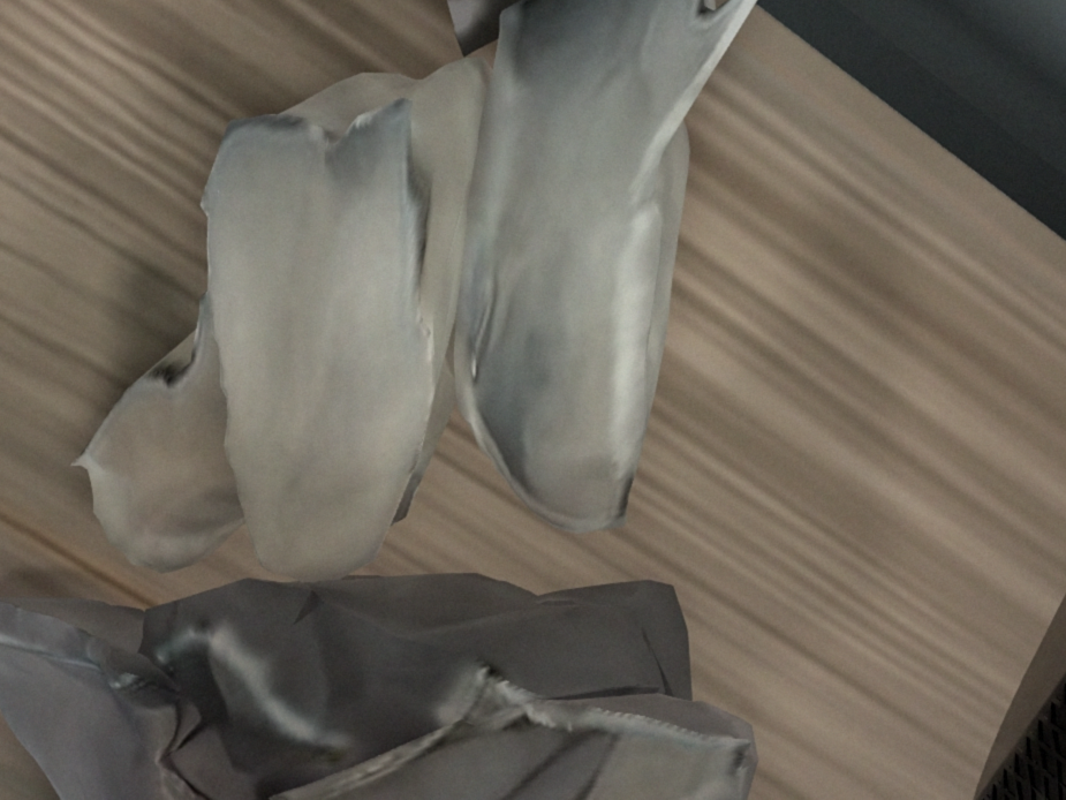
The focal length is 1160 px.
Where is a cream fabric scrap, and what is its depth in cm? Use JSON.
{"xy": [311, 357], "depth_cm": 16.1}
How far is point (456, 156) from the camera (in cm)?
16.2
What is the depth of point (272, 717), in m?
0.172
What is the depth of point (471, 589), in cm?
20.1
